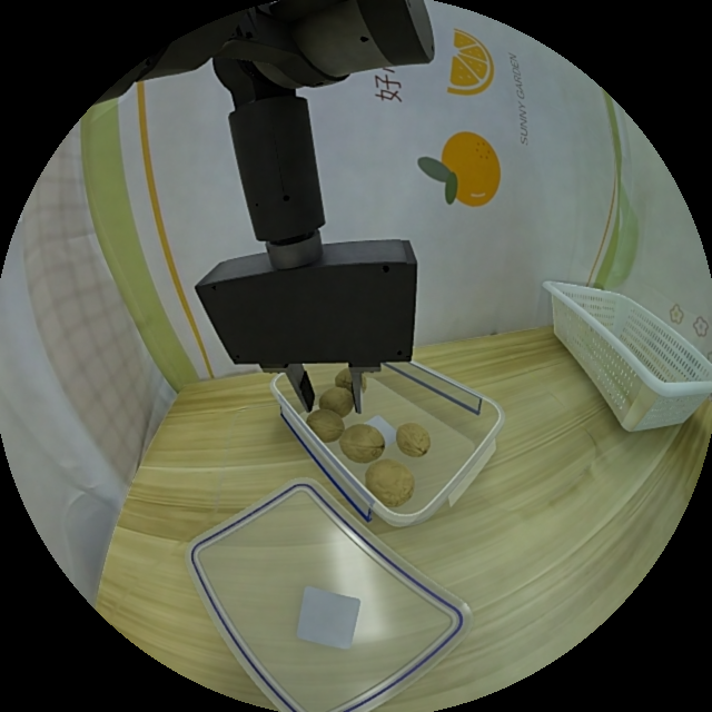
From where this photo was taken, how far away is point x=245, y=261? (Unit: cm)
16.9 cm
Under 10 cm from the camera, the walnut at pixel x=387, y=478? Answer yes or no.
No
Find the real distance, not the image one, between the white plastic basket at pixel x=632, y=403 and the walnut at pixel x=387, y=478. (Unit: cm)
30.1 cm
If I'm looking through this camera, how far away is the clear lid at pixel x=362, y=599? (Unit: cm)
11.3 cm
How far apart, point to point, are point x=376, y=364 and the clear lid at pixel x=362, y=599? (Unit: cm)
18.1 cm
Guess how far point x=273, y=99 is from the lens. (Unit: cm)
7.2 cm
